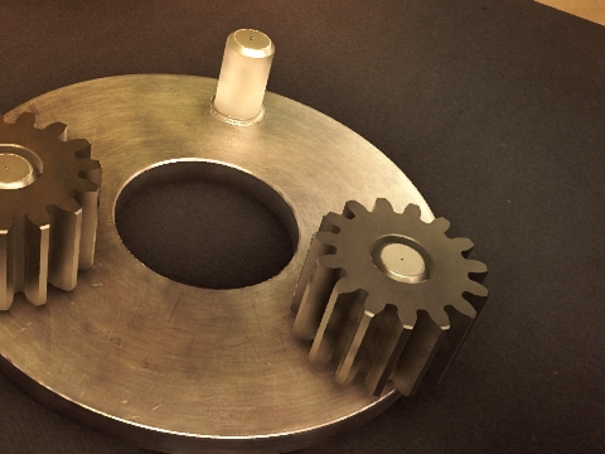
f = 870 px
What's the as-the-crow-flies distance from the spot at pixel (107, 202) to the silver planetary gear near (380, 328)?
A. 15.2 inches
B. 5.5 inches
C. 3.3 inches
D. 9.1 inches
C
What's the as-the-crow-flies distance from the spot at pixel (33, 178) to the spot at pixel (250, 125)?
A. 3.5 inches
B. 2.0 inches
A
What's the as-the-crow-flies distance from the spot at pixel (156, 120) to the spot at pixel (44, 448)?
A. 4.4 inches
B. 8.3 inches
A
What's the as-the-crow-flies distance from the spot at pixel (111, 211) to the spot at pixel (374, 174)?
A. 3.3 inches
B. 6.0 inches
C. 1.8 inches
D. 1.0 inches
A
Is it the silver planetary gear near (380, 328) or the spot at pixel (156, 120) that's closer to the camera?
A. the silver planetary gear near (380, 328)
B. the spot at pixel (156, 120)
A
